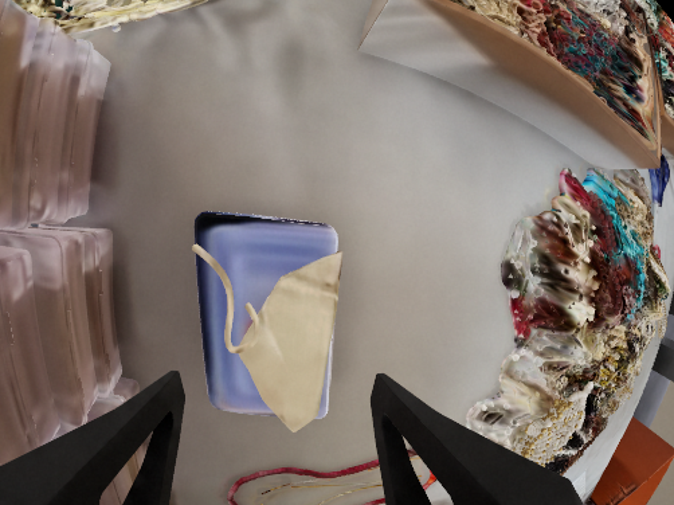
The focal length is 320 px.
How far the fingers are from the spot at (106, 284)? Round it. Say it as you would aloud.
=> Thirteen centimetres
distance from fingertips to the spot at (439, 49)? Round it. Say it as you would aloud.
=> Nineteen centimetres
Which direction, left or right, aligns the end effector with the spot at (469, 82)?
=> Right
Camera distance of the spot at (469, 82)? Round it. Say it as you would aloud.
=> Fifteen centimetres
